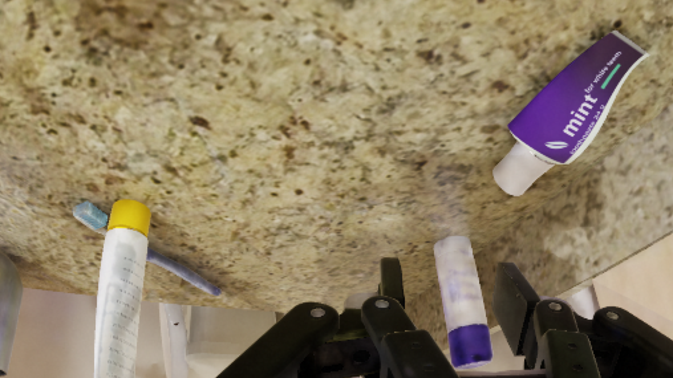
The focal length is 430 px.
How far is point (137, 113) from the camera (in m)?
0.205
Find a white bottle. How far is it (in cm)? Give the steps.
Pixel: (457, 301)
Opposite edges: (439, 286), (478, 278)
Size in pixels = √((478 - 439)² + (286 - 278)²) = 40 px
Actual size ≈ 3.4 cm
Distance from the camera = focal length · actual size / size in pixels = 430 · 3.4 / 40 = 36.5 cm
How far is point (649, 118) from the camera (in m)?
0.253
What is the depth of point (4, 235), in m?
0.281
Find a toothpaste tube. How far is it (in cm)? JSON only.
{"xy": [595, 73], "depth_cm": 20.5}
